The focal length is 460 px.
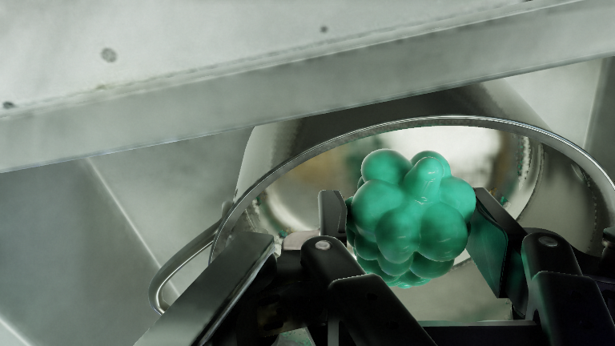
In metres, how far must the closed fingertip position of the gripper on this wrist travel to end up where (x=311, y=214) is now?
0.05

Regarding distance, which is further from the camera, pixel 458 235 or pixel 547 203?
pixel 547 203

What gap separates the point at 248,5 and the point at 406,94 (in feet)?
0.12

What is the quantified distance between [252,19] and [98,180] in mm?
138

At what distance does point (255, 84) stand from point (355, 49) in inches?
0.84

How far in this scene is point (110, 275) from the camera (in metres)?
0.20

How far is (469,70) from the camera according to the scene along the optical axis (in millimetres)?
92

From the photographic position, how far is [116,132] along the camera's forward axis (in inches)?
3.95

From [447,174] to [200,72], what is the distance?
0.09 metres

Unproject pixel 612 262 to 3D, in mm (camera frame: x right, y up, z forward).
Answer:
(76, -22, 115)

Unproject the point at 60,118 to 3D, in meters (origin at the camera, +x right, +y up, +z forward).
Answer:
(-0.053, 0.012, 0.098)

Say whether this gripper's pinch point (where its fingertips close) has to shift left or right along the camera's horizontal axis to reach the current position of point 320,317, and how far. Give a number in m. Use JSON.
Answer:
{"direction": "left", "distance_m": 0.031}

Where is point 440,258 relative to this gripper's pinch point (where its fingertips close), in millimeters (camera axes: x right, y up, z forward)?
(6, -13, -30)

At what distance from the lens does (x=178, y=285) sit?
24.6 cm

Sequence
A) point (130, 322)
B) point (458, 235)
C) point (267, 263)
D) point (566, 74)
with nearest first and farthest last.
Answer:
point (267, 263) < point (458, 235) < point (566, 74) < point (130, 322)

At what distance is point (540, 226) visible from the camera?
0.592 feet

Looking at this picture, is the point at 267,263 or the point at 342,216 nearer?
the point at 267,263

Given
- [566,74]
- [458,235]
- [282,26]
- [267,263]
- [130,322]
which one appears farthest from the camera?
[130,322]

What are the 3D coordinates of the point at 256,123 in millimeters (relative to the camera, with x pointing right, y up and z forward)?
(-11, 11, 99)

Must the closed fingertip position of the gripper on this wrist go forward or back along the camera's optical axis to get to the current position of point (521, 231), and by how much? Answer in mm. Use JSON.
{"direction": "back", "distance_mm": 38}

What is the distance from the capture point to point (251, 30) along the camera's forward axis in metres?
0.09

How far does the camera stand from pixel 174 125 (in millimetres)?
99

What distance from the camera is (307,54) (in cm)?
9.0

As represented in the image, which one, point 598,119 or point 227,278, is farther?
point 598,119

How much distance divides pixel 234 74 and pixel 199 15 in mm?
13

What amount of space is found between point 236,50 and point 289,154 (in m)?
0.04

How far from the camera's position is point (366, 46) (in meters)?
0.09
